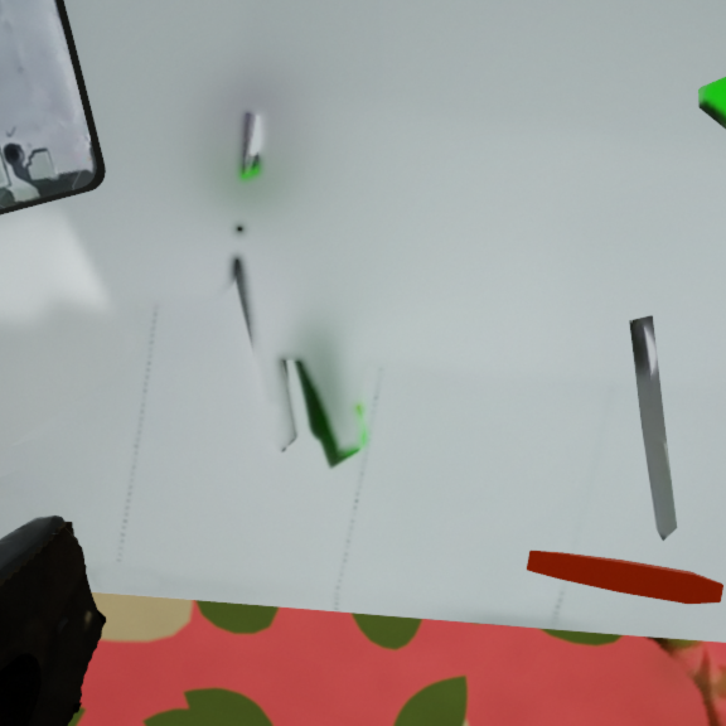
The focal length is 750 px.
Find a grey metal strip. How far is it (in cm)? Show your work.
Location: (658, 460)
Edges: (640, 317), (666, 538)
Size in the image = √((666 − 640)² + (538 − 317)²) = 223 px
Real size ≈ 9.4 cm
Distance from the camera = focal length × real size / size in the image = 750 × 9.4 / 223 = 31.6 cm
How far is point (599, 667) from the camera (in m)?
0.522
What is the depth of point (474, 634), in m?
0.521
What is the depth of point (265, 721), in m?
0.525
